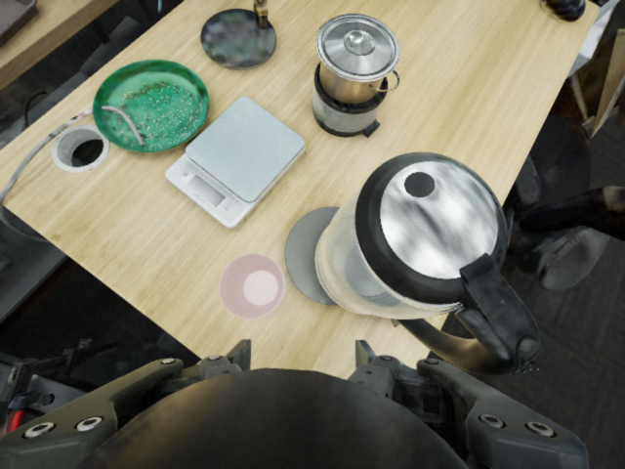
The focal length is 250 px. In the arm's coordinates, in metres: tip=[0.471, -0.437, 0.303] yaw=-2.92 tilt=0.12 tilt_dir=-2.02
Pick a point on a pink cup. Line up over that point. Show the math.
Pink cup: pixel (260, 281)
Going straight down, the gripper lands at: (297, 320)
Error right in the picture ≈ -0.058 m
Error up in the picture ≈ 0.057 m
Picture right, in the arm's axes = (cos(yaw), sin(yaw)) = (cos(-2.92), sin(-2.92)) = (-0.976, -0.220)
Picture up, in the arm's axes = (-sin(yaw), cos(yaw)) = (0.220, -0.976)
Move = error right × picture right + error up × picture up = -0.058 × (-0.976, -0.220) + 0.057 × (0.220, -0.976) = (0.069, -0.043) m
New position = tip + move = (0.471, -0.437) + (0.069, -0.043) = (0.540, -0.480) m
Length of the move = √(0.069² + (-0.043)²) = 0.081 m
Already lined up (within 0.02 m)? 0.081 ≥ 0.02, so no
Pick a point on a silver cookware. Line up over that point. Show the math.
Silver cookware: pixel (355, 47)
Going straight down, the gripper lands at: (297, 320)
Error right in the picture ≈ 0.075 m
Error up in the picture ≈ 0.380 m
Picture right, in the arm's axes = (cos(yaw), sin(yaw)) = (cos(-2.92), sin(-2.92)) = (-0.976, -0.220)
Picture up, in the arm's axes = (-sin(yaw), cos(yaw)) = (0.220, -0.976)
Move = error right × picture right + error up × picture up = 0.075 × (-0.976, -0.220) + 0.380 × (0.220, -0.976) = (0.010, -0.387) m
New position = tip + move = (0.471, -0.437) + (0.010, -0.387) = (0.481, -0.824) m
Length of the move = √(0.010² + (-0.387)²) = 0.387 m
Already lined up (within 0.02 m)? 0.387 ≥ 0.02, so no
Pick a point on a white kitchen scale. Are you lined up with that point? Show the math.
White kitchen scale: pixel (234, 179)
Going straight down, the gripper lands at: (297, 320)
Error right in the picture ≈ -0.106 m
Error up in the picture ≈ 0.220 m
Picture right, in the arm's axes = (cos(yaw), sin(yaw)) = (cos(-2.92), sin(-2.92)) = (-0.976, -0.220)
Picture up, in the arm's axes = (-sin(yaw), cos(yaw)) = (0.220, -0.976)
Move = error right × picture right + error up × picture up = -0.106 × (-0.976, -0.220) + 0.220 × (0.220, -0.976) = (0.152, -0.191) m
New position = tip + move = (0.471, -0.437) + (0.152, -0.191) = (0.623, -0.628) m
Length of the move = √(0.152² + (-0.191)²) = 0.244 m
Lined up (within 0.02 m)? 0.244 ≥ 0.02, so no
